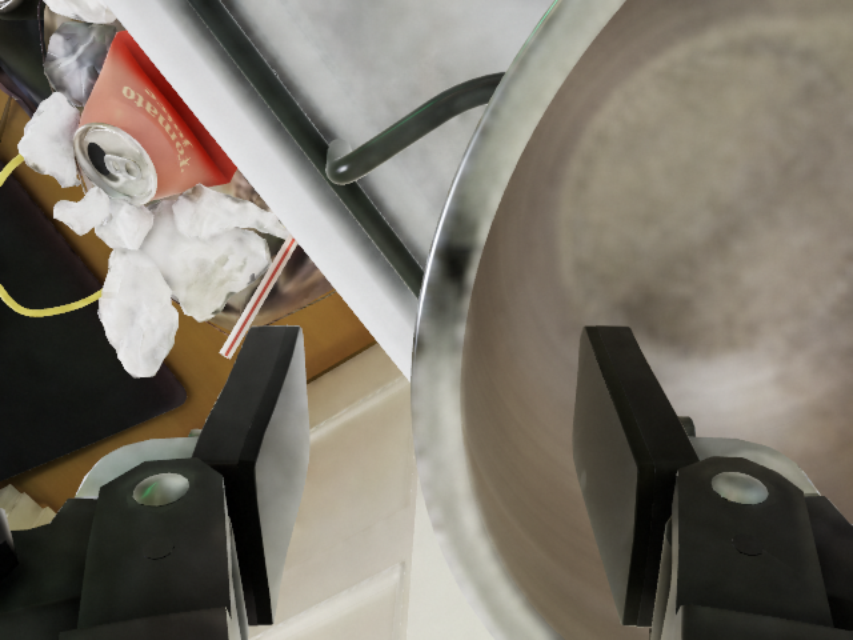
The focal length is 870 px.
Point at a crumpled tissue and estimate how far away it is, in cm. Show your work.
Pixel: (172, 256)
Endpoints: (105, 333), (247, 200)
Span in pixels = sqrt((247 - 105)^2 + (333 - 200)^2) = 195 px
Physical span: about 11.8 cm
Distance = focal length * physical span / span in pixels = 870 * 11.8 / 195 = 52.6 cm
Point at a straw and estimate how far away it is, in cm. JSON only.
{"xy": [232, 339], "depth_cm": 52.1}
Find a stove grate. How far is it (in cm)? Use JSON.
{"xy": [313, 146], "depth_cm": 24.5}
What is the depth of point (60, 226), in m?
1.260
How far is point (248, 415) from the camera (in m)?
0.098
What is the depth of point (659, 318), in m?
0.231
